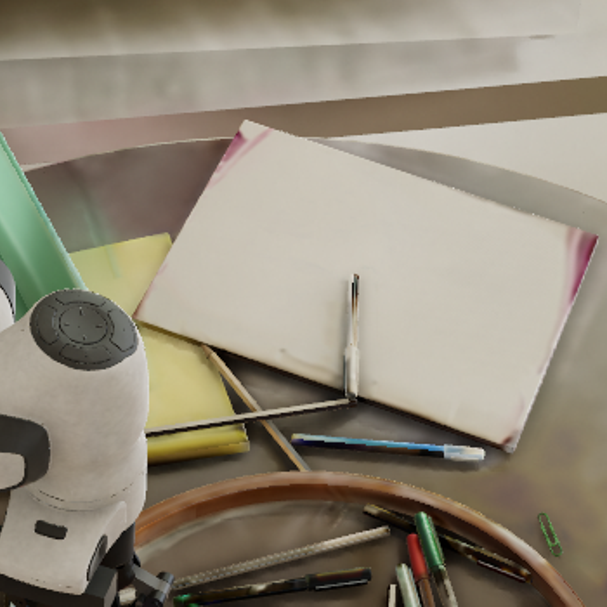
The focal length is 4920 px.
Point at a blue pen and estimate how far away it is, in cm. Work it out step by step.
Pixel: (385, 446)
Edge pixels: (291, 439), (443, 452)
Size in the image = √((443 - 291)² + (452 - 439)²) = 153 px
True size ≈ 11.5 cm
Distance = focal length · true size / size in the image = 4920 · 11.5 / 153 = 369.8 cm
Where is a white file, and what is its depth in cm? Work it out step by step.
Pixel: (458, 300)
Edge pixels: (187, 219), (556, 345)
Size in the image = √((556 - 187)² + (345 - 219)²) = 390 px
True size ≈ 30.6 cm
Distance = focal length · true size / size in the image = 4920 · 30.6 / 390 = 386.0 cm
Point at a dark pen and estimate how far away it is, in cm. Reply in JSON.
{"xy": [214, 595], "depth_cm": 356.1}
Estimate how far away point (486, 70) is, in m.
4.96
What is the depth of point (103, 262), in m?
3.79
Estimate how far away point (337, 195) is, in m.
3.84
